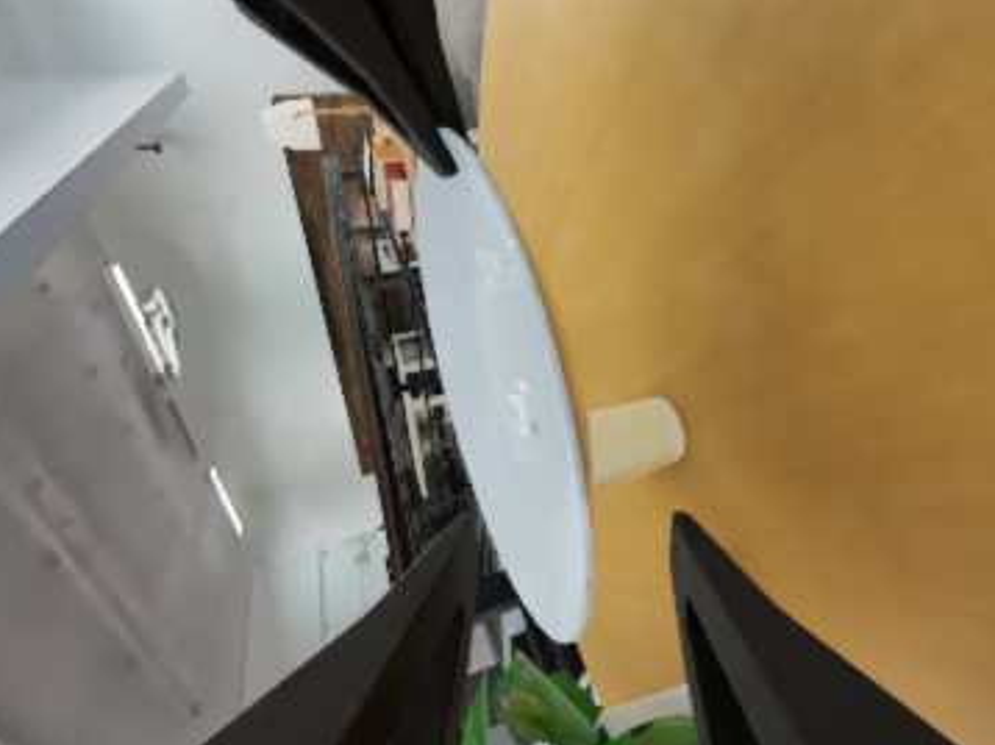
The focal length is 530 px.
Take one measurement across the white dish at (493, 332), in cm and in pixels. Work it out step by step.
Actual span ~ 13.1 cm
Edges: (448, 127), (576, 638)
Span in the image = sqrt((576 - 448)**2 + (638 - 127)**2) = 527 px
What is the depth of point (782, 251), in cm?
25.7
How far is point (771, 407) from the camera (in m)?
0.284
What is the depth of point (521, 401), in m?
0.176
